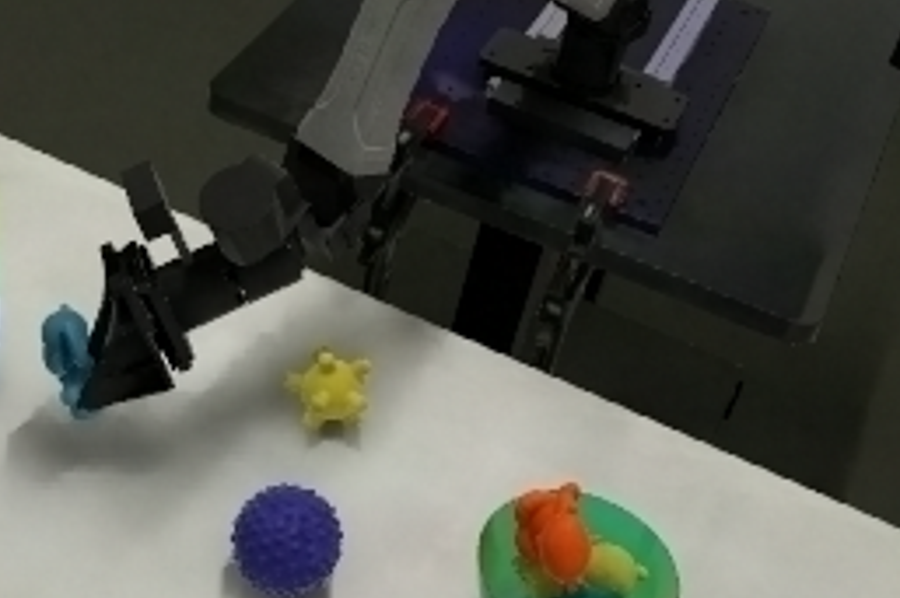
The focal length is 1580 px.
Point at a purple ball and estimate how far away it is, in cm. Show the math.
Position in the image: (285, 550)
Edges: (231, 540), (339, 540)
Size in the image = 339 − 231 = 108 px
Physical size ≈ 8.1 cm
Depth = focal length × physical size / size in the image = 1580 × 8.1 / 108 = 118.5 cm
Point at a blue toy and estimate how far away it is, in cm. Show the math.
Position in the image: (75, 365)
Edges: (59, 311), (79, 419)
Size in the image = √((79 − 59)² + (419 − 311)²) = 110 px
Physical size ≈ 9.0 cm
Depth = focal length × physical size / size in the image = 1580 × 9.0 / 110 = 129.3 cm
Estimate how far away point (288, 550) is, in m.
1.166
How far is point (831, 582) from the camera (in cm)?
131.0
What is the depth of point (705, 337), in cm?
267.2
